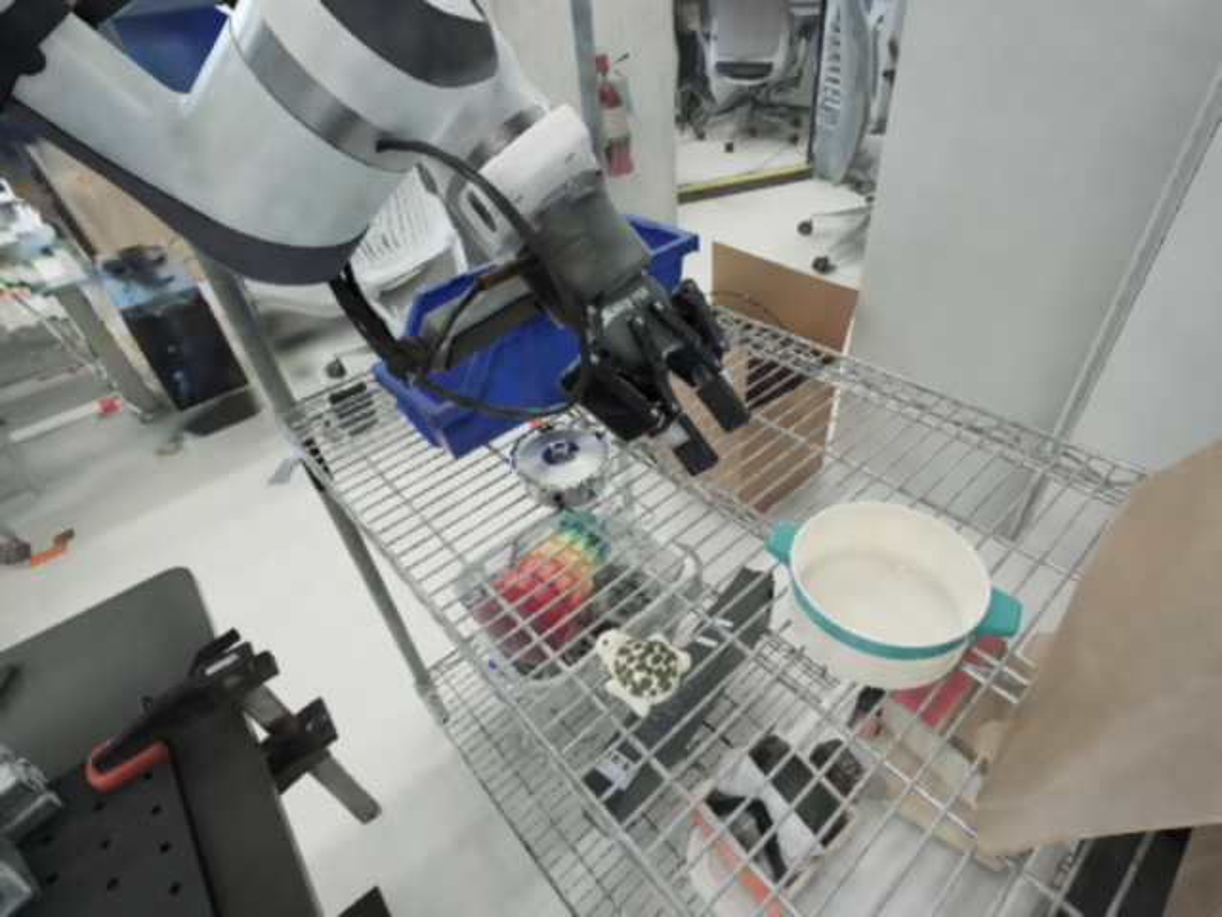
Question: Camera distance of the white toy located at (631, 661) (centimetres)? Roughly is fine. Leave out the unit.
Answer: 42

Question: Let's figure out how wide the white bowl is. (Unit: centimetres) Roughly is fine. Leave out the unit.
Answer: 13

Question: How far apart, point to point, are the white bowl located at (930, 600) and the silver pot lid located at (571, 461) (centimetres)? Roughly is fine. Leave out the unit.
Answer: 31

Question: For this photo, is the silver pot lid located at (571, 461) or the white bowl closer to the camera?
Answer: white bowl

